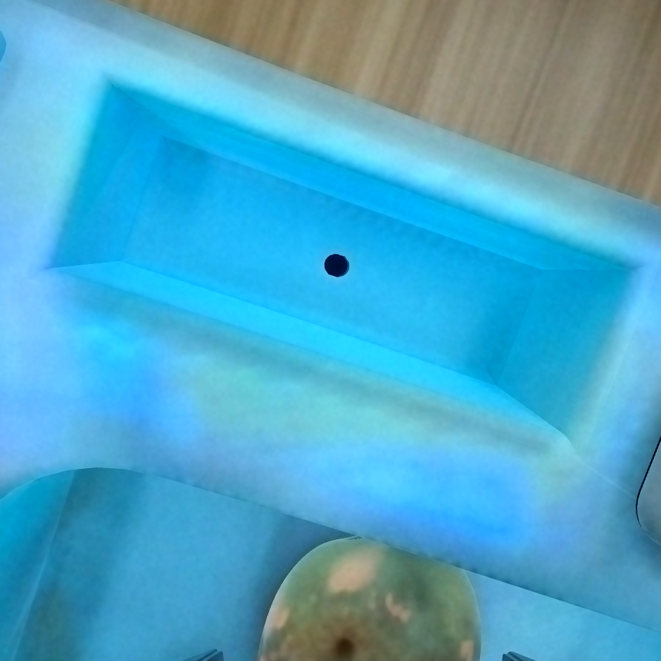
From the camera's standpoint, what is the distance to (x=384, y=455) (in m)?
0.102

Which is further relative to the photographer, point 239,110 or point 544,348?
point 544,348

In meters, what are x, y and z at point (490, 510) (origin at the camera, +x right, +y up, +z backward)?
(0.028, -0.031, -0.105)

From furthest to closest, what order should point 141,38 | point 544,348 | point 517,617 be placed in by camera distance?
1. point 517,617
2. point 544,348
3. point 141,38

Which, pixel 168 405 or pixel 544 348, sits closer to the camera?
pixel 168 405

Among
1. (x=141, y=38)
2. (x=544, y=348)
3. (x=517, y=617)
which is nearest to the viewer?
(x=141, y=38)

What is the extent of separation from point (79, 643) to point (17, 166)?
13.2 cm

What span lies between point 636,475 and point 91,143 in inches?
4.23

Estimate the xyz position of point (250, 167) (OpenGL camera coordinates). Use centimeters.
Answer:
(-1.7, 3.5, -12.9)

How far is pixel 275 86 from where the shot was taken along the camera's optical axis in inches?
3.69

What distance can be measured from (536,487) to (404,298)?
0.168ft

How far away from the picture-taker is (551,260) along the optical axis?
0.120 meters

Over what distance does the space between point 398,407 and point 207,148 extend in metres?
0.067

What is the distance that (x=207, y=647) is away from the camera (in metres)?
0.167

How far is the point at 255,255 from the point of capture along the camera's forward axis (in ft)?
0.439

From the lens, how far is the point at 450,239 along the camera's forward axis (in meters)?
0.135

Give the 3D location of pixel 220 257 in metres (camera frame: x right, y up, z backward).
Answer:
(-0.024, 0.016, -0.133)

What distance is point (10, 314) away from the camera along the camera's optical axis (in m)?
0.095

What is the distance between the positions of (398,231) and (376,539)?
6.6 cm

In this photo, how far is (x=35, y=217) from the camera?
0.094m

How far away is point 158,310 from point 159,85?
3.5cm

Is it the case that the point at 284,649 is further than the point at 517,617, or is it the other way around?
the point at 517,617

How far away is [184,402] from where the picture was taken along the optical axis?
0.099 meters
